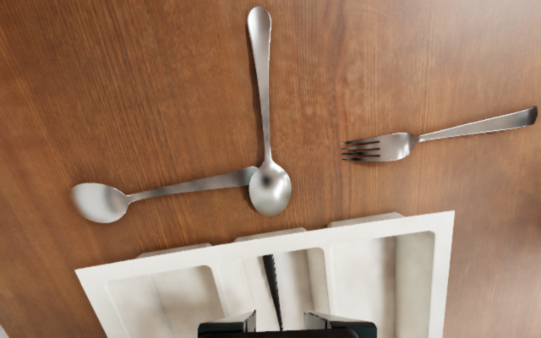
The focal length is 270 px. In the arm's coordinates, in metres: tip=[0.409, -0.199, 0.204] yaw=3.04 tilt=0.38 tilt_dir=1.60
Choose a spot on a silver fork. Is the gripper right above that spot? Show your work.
Silver fork: at (405, 144)
Going straight down, the gripper lands at: (271, 236)
Error right in the picture ≈ 0.121 m
Error up in the picture ≈ 0.105 m
Picture right, in the arm's axes = (cos(yaw), sin(yaw)) = (cos(3.04), sin(3.04)) = (-0.995, 0.101)
Picture up, in the arm's axes = (-sin(yaw), cos(yaw)) = (-0.101, -0.995)
Move = error right × picture right + error up × picture up = 0.121 × (-0.995, 0.101) + 0.105 × (-0.101, -0.995) = (-0.131, -0.092) m
Goal = tip + move = (0.409, -0.199) + (-0.131, -0.092) = (0.278, -0.291) m
Distance to move = √((-0.131)² + (-0.092)²) = 0.160 m
Lined up (within 0.02 m)? 0.160 ≥ 0.02, so no
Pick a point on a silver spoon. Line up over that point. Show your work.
Silver spoon: at (88, 205)
Going straight down, the gripper lands at: (271, 236)
Error right in the picture ≈ -0.170 m
Error up in the picture ≈ 0.051 m
Picture right, in the arm's axes = (cos(yaw), sin(yaw)) = (cos(3.04), sin(3.04)) = (-0.995, 0.101)
Picture up, in the arm's axes = (-sin(yaw), cos(yaw)) = (-0.101, -0.995)
Move = error right × picture right + error up × picture up = -0.170 × (-0.995, 0.101) + 0.051 × (-0.101, -0.995) = (0.164, -0.068) m
Goal = tip + move = (0.409, -0.199) + (0.164, -0.068) = (0.573, -0.267) m
Distance to move = √(0.164² + (-0.068)²) = 0.178 m
Already lined up (within 0.02 m)? 0.178 ≥ 0.02, so no
